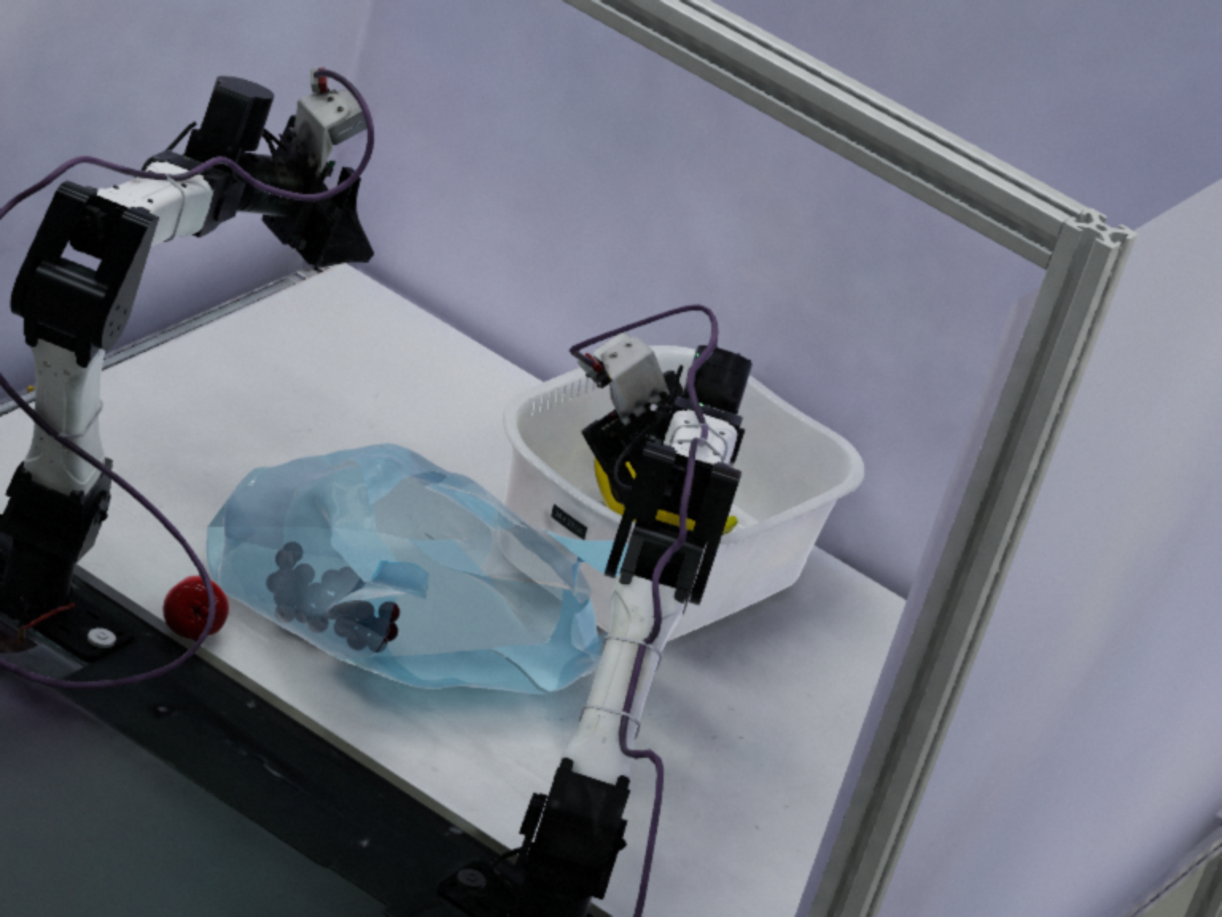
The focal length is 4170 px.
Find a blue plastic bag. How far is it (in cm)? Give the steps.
Location: (389, 532)
Opposite edges: (369, 670), (458, 474)
Size in the image = √((458 − 369)² + (670 − 474)²) = 215 px
Physical size ≈ 20.2 cm
Distance = focal length × physical size ÷ size in the image = 4170 × 20.2 ÷ 215 = 391.8 cm
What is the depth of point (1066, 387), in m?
2.934
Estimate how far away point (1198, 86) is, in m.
3.950
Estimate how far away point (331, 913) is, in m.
3.634
